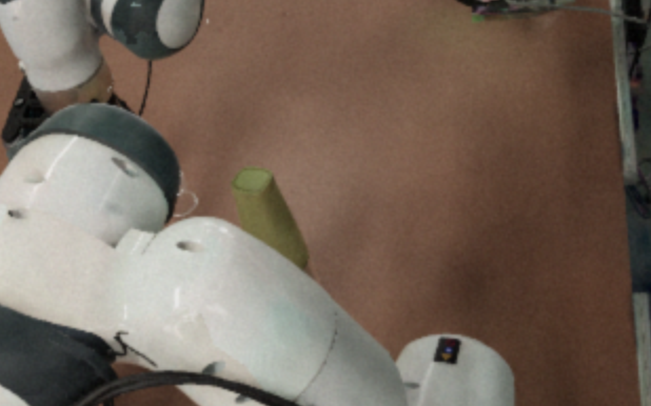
How far away from the viewer does the point at (548, 32) sit in m? Return JSON.
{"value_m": 1.59}
Which is the far one, the point at (201, 331) or the point at (336, 194)? Return JSON.
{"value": "point at (336, 194)"}
From this vantage point, how far off is the point at (363, 215) in m? Return JSON.
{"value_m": 1.43}
Compute the norm of the vector from the point at (371, 116) to the point at (470, 22). (in m) Return JSON.
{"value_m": 0.24}
If I drew a straight line from the point at (363, 215) to the point at (296, 177), how long would it be in m? Return JSON.
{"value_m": 0.13}
Find the distance between the point at (548, 32) and the point at (336, 194). (in m) Return JSON.
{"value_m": 0.43}
How far does the point at (470, 22) lie from the point of view of this shot in m? Return JSON.
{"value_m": 1.64}
Looking at this photo, what's the depth of the point at (296, 177) in m? Return JSON.
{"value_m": 1.50}
